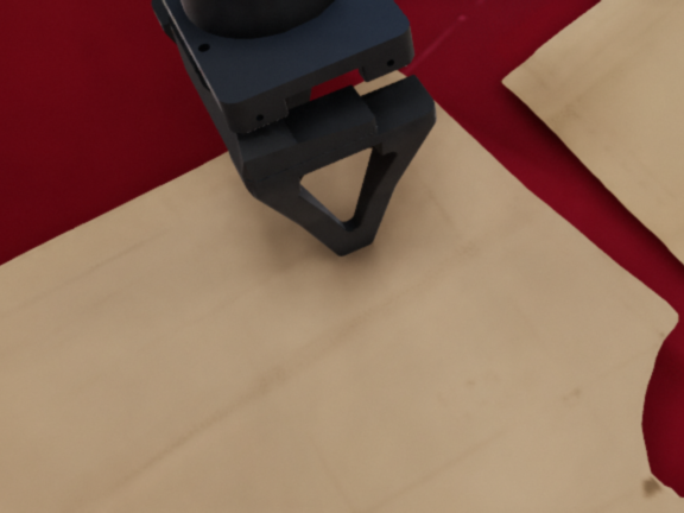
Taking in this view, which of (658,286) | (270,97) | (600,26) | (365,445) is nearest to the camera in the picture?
(270,97)

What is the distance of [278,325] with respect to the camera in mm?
445

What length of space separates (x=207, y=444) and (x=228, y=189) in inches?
4.32

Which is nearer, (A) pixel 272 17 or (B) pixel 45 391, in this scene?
(A) pixel 272 17

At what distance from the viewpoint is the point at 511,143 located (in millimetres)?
531

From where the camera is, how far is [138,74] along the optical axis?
56.6cm

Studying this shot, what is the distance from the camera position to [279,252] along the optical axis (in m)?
0.46

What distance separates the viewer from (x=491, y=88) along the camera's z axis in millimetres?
549

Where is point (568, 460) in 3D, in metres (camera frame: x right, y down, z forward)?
(0.075, 0.068, 0.406)

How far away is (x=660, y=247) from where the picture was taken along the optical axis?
0.50 m

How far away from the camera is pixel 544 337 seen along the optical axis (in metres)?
0.43

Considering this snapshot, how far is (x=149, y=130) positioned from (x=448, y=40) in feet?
0.47

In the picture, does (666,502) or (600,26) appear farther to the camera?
(600,26)

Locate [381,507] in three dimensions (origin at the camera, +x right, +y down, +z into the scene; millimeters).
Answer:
(13, 83, 404)

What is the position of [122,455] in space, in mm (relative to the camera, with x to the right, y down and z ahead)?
(-77, 70, 426)

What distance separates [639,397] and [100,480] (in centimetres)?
18.8

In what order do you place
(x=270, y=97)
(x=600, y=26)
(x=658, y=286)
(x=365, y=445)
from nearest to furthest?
(x=270, y=97) < (x=365, y=445) < (x=658, y=286) < (x=600, y=26)

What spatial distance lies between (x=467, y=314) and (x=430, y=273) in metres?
0.02

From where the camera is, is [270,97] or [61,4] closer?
[270,97]

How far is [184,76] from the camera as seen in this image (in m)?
0.56

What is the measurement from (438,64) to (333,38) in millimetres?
184

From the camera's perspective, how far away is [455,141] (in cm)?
48.0

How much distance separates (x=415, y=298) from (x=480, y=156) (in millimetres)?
68
